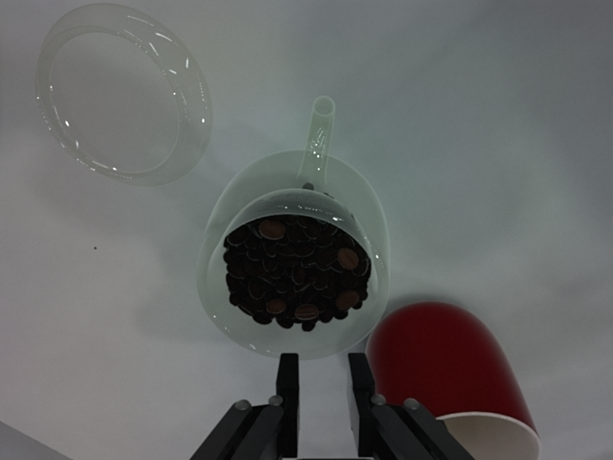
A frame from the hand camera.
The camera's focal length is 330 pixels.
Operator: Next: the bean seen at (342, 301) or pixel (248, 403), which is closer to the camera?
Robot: pixel (248, 403)
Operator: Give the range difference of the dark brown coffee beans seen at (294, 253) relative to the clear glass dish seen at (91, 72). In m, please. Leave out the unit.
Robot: -0.02
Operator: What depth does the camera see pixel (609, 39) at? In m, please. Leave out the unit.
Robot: 0.16
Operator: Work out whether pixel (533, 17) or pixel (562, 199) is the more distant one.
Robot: pixel (562, 199)
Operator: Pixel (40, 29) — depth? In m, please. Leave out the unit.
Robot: 0.17
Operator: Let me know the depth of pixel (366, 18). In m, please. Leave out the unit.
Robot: 0.16
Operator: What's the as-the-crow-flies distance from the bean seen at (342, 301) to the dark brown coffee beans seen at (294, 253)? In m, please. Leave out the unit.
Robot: 0.03
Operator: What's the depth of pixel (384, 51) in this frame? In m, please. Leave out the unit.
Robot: 0.17
